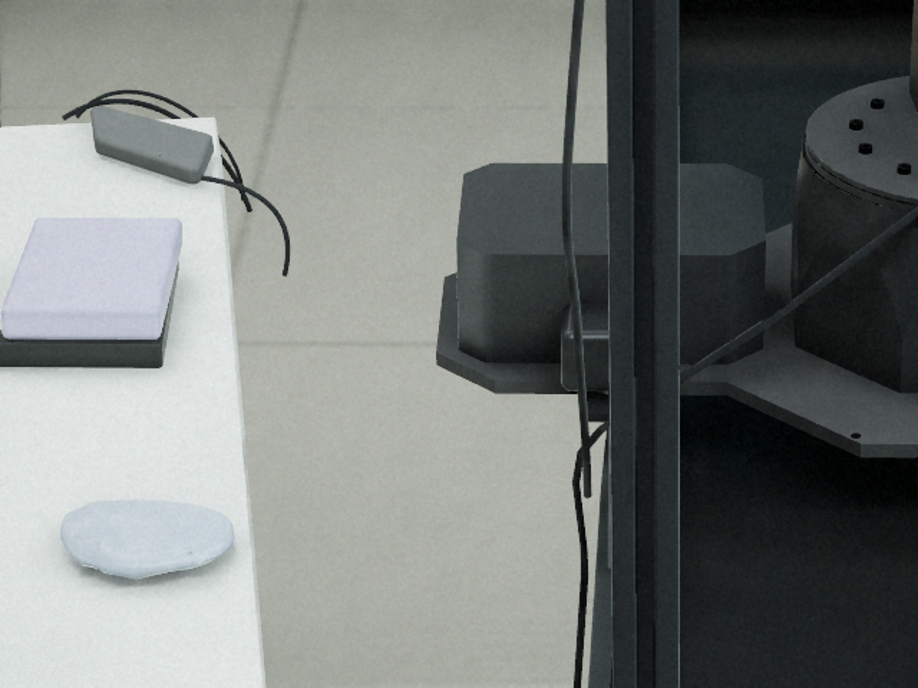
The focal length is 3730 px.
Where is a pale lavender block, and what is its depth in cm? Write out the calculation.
Position in the image: (115, 303)
Opposite edges: (7, 293), (174, 293)
Size in pixels = 174 - 7 = 167 px
Physical size ≈ 7.0 cm
Distance from the camera = focal length * physical size / size in pixels = 3730 * 7.0 / 167 = 156.3 cm
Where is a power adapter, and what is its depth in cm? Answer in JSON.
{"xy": [157, 138], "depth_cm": 170.0}
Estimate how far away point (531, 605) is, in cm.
273.4
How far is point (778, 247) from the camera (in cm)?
147.4
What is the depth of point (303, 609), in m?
2.737
